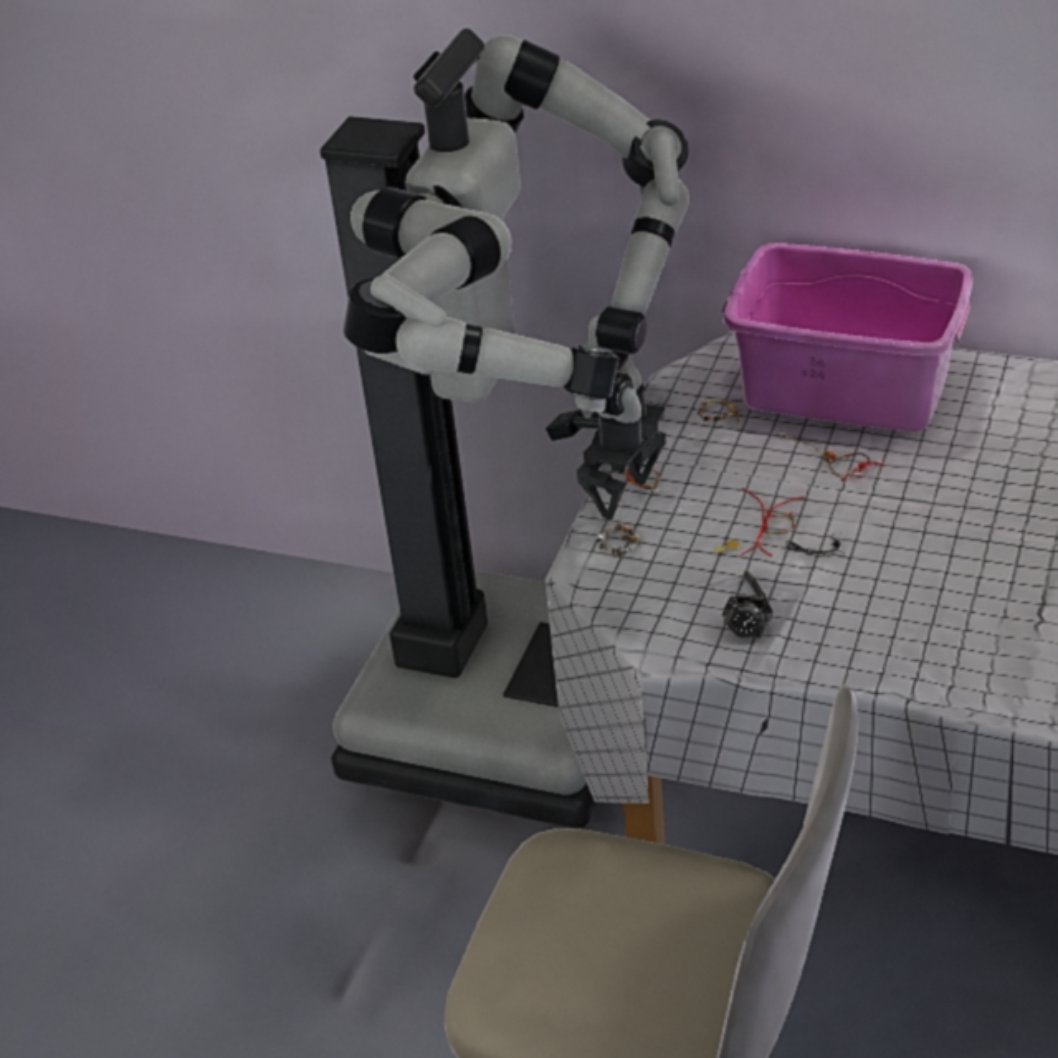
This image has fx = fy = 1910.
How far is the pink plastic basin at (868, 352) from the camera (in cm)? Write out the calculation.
True size ≈ 35.2 cm
Edge pixels: (722, 319), (951, 350)
Apparent size = √((951 - 722)² + (350 - 319)²) = 231 px
Distance = focal length · true size / apparent size = 1910 · 35.2 / 231 = 291.0 cm
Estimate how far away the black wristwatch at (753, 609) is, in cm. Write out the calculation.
True size ≈ 6.5 cm
Edge pixels: (730, 596), (771, 619)
Apparent size = √((771 - 730)² + (619 - 596)²) = 47 px
Distance = focal length · true size / apparent size = 1910 · 6.5 / 47 = 264.1 cm
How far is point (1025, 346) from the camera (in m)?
3.138
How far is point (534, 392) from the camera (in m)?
3.550
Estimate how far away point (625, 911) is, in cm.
264.3
